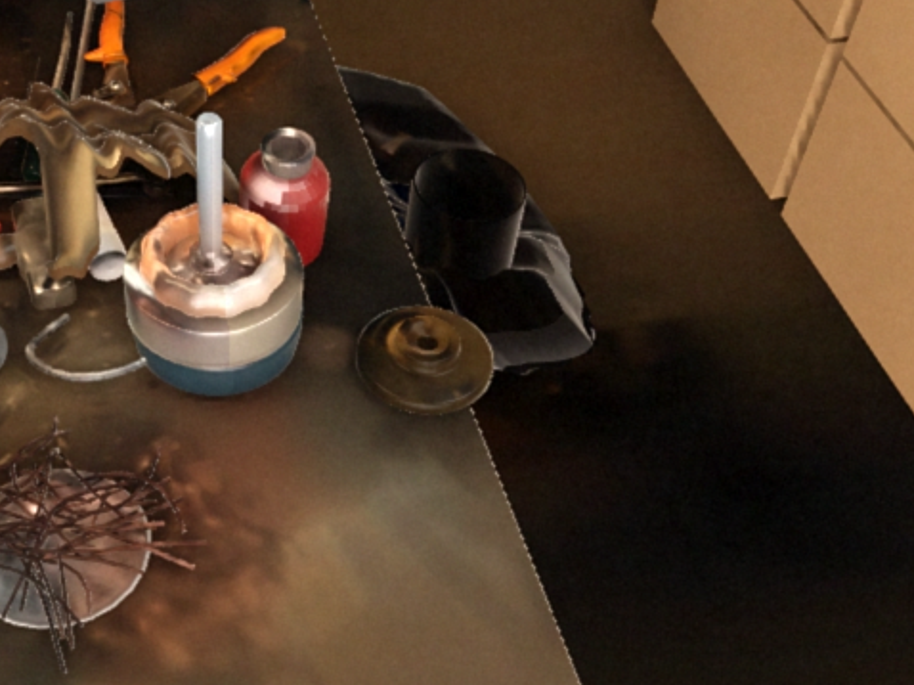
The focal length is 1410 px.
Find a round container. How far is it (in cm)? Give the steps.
Location: (205, 320)
Opposite edges: (126, 313), (273, 225)
Apparent size = √((273 − 126)² + (313 − 225)²) = 171 px
Actual size ≈ 10.9 cm
Depth = focal length × actual size ÷ apparent size = 1410 × 10.9 ÷ 171 = 89.9 cm
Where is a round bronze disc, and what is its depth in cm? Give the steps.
Location: (452, 364)
Opposite edges: (355, 360), (492, 360)
Apparent size = 492 − 355 = 137 px
Actual size ≈ 9.2 cm
Depth = focal length × actual size ÷ apparent size = 1410 × 9.2 ÷ 137 = 94.7 cm
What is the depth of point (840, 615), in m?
1.724
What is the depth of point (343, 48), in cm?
247.8
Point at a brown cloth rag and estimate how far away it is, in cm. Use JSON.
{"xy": [73, 232], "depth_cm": 95.2}
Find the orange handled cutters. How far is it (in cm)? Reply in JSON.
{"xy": [184, 100], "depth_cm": 111.5}
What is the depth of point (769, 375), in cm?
199.8
